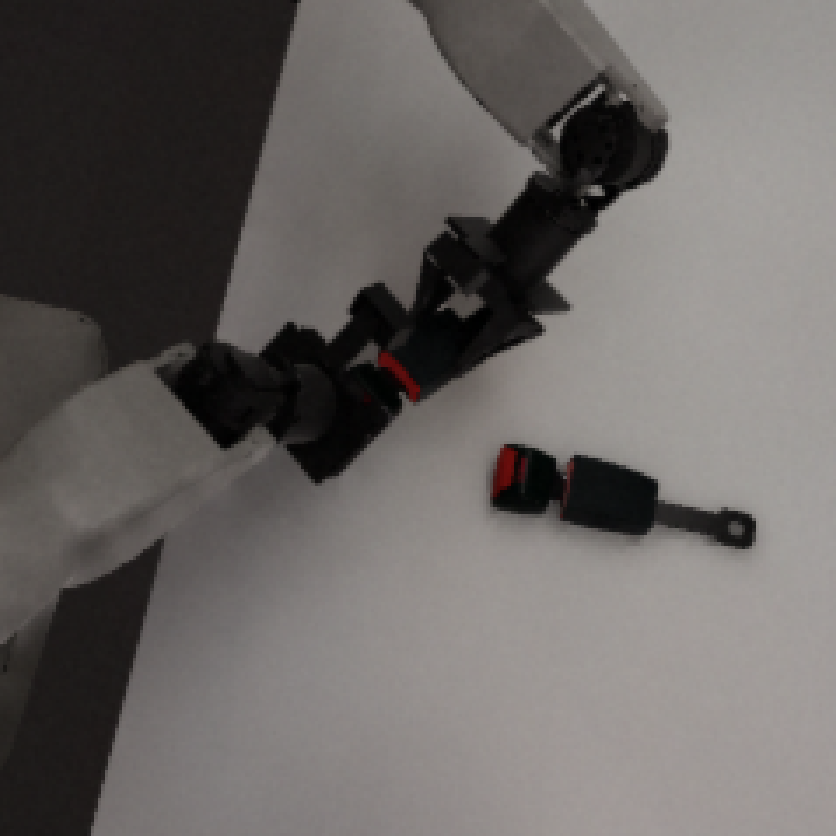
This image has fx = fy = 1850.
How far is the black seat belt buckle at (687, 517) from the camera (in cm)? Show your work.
Real span ≈ 15.9 cm
Opposite edges: (567, 487), (755, 534)
Span in the image = √((755 - 567)² + (534 - 487)²) = 194 px
Depth = focal length × real span / span in the image = 1850 × 15.9 / 194 = 151.6 cm
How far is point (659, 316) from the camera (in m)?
1.582
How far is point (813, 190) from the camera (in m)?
1.657
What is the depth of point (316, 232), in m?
1.600
